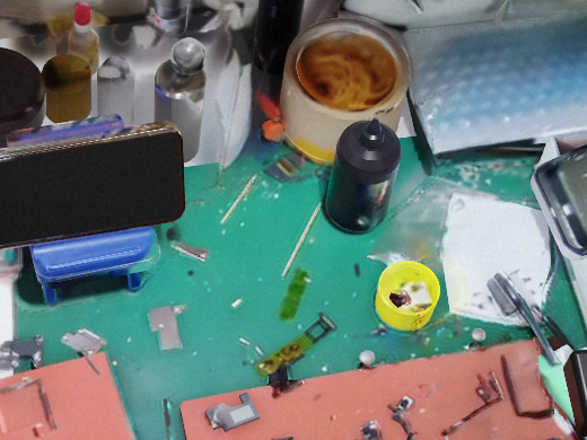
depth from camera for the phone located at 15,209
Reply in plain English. The depth is 3.7 feet.
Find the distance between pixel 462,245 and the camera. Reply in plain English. Depth: 4.1 feet.
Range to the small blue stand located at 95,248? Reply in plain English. It's about 3.8 feet away.
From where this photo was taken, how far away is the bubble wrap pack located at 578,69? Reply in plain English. Around 4.2 feet.
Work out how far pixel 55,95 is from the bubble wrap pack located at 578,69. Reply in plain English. Approximately 1.2 feet.
